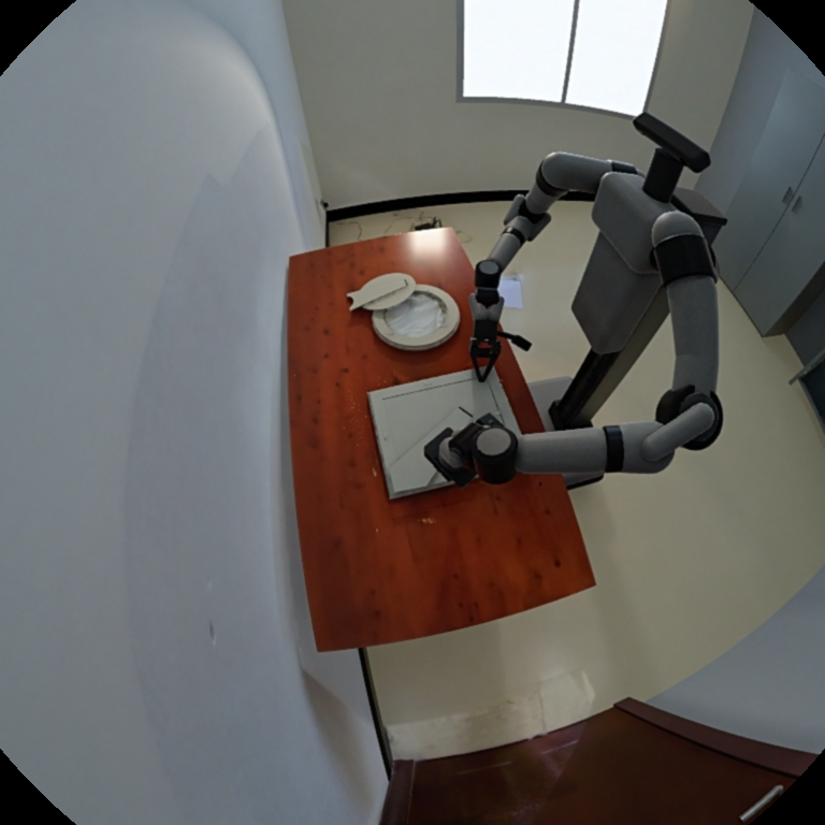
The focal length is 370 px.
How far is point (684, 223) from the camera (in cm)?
36.1
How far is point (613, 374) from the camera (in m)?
0.987
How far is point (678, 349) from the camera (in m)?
0.404
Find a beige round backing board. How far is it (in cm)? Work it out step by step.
Position in the image: (374, 293)
Endpoints: (353, 302), (414, 282)
Apparent span = √((414 - 353)² + (302 - 282)²) = 64 px
Physical span ≈ 18.4 cm
Distance = focal length · physical span / apparent span = 370 · 18.4 / 64 = 106.4 cm
